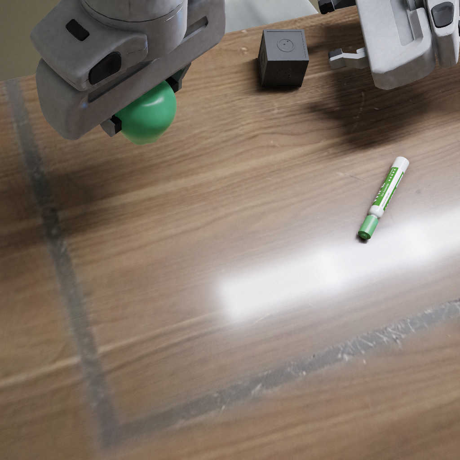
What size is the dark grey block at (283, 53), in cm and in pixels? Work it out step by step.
Real size ≈ 7.4 cm
Edge pixels: (283, 29), (283, 87)
Size in the image = 87 − 29 = 58 px
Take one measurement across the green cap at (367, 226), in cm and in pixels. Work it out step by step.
Real size ≈ 2.9 cm
Edge pixels: (362, 238), (373, 216)
Size in the image = √((373 − 362)² + (238 − 216)²) = 25 px
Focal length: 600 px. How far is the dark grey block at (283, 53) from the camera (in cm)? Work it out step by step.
Depth = focal length × real size ÷ size in the image = 600 × 7.4 ÷ 58 = 76.6 cm
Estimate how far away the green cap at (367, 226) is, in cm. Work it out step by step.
Depth = focal length × real size ÷ size in the image = 600 × 2.9 ÷ 25 = 69.6 cm
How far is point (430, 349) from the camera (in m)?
0.68
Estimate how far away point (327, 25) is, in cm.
86.9
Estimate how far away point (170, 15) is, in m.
0.47
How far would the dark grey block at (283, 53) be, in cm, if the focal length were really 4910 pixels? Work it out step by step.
Depth = focal length × real size ÷ size in the image = 4910 × 7.4 ÷ 58 = 626.4 cm
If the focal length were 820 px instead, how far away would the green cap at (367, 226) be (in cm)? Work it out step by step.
Depth = focal length × real size ÷ size in the image = 820 × 2.9 ÷ 25 = 95.1 cm
